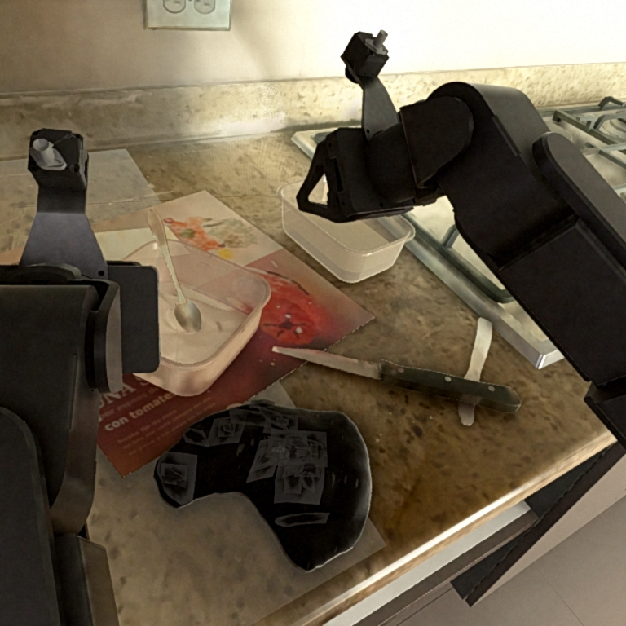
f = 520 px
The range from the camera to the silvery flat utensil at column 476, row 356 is 52.4 centimeters.
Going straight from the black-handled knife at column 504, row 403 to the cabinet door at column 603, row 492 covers 65.4 centimeters.
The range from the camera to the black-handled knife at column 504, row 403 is 46.5 centimeters.
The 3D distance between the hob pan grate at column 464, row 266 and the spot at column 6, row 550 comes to 53.5 centimeters.
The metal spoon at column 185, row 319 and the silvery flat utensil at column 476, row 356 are 28.8 centimeters apart.
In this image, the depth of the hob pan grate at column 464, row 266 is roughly 60.4 centimeters.
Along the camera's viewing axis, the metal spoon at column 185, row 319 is 49.0 centimeters out.
